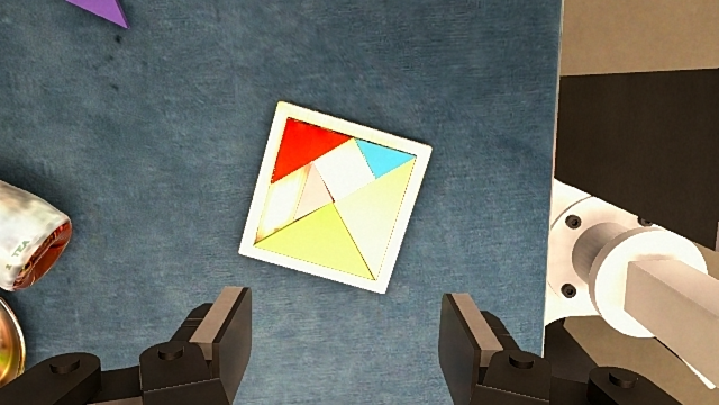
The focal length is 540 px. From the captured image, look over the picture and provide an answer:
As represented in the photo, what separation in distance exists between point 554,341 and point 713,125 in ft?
2.342

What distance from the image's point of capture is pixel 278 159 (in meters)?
0.388

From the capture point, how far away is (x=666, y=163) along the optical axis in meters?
0.481

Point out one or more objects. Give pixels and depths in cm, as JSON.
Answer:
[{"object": "tangram tray", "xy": [270, 214], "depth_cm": 40.4}]

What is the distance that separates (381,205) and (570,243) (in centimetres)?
66.1

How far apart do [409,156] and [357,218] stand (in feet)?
0.195

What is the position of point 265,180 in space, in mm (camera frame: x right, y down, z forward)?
(-68, -16, 392)

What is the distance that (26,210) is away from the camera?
358 millimetres

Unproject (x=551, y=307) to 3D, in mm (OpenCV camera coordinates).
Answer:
(351, 193, 985)

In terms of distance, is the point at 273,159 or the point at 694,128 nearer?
the point at 273,159

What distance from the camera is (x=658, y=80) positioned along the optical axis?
1.606 feet

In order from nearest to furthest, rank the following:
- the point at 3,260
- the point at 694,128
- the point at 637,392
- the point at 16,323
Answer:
the point at 637,392 → the point at 3,260 → the point at 16,323 → the point at 694,128

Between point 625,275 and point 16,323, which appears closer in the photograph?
point 16,323

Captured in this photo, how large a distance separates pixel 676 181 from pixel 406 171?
9.99 inches

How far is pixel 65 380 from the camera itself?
9.7 cm

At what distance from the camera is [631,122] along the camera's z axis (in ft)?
1.769

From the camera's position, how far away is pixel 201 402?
0.084 meters

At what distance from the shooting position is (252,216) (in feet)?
1.304
